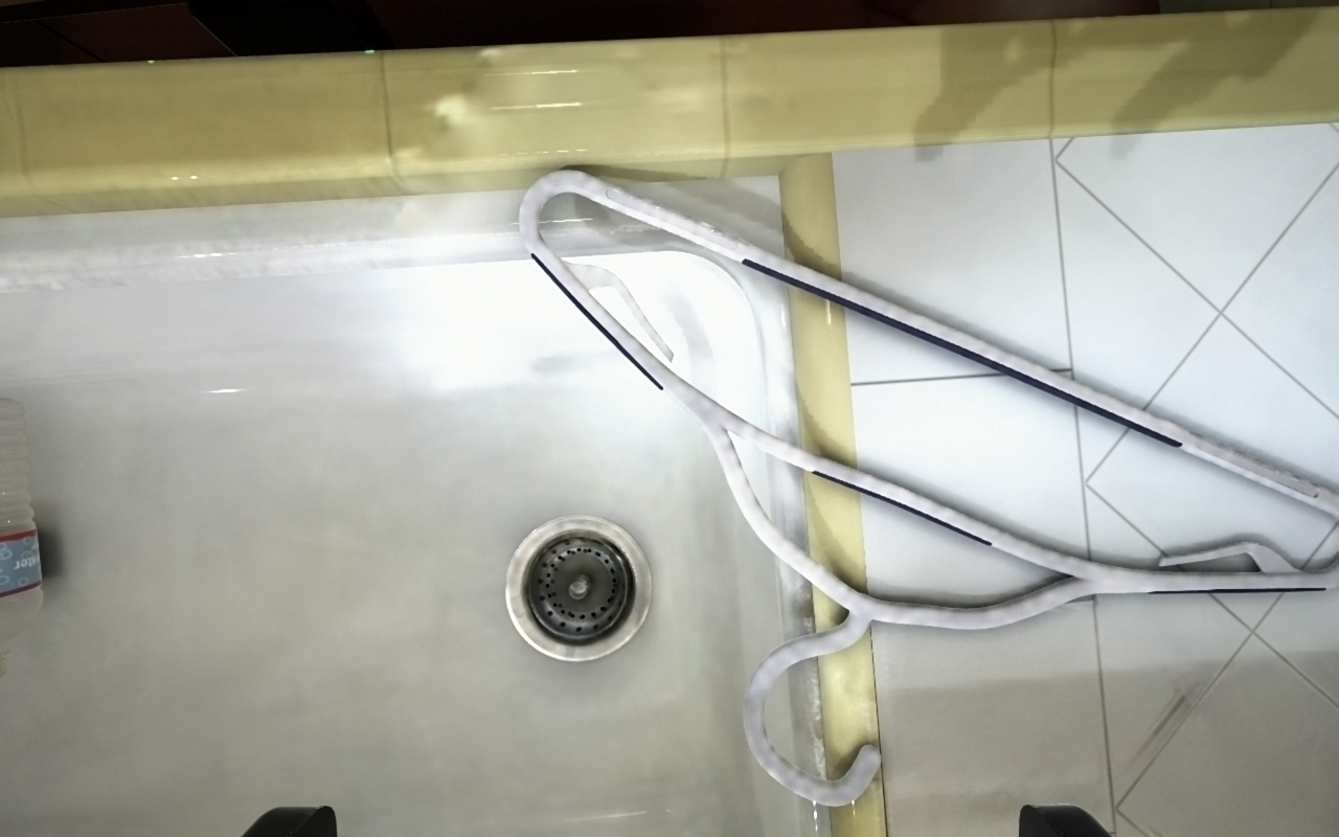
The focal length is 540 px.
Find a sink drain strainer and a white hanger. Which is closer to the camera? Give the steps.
Sink drain strainer: at (595, 594), depth ≈ 44.7 cm
White hanger: at (575, 290), depth ≈ 24.5 cm
Compare the depths: 24.5 < 44.7
Closer to the camera: white hanger
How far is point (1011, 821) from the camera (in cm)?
25.3
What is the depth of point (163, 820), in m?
0.404
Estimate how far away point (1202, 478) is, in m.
0.261
